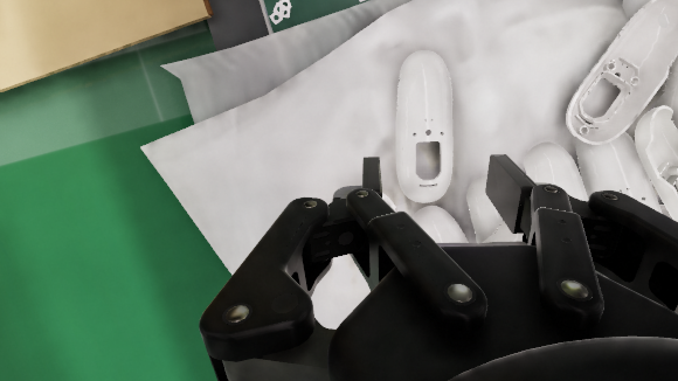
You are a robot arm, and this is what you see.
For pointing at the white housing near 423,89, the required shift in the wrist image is up.
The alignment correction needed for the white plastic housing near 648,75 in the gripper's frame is 14.1 cm right and 3.9 cm up.
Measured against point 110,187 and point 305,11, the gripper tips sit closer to point 305,11.
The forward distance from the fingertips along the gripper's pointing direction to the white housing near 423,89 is 4.6 cm.
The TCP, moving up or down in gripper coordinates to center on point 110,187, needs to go 4.4 cm down.
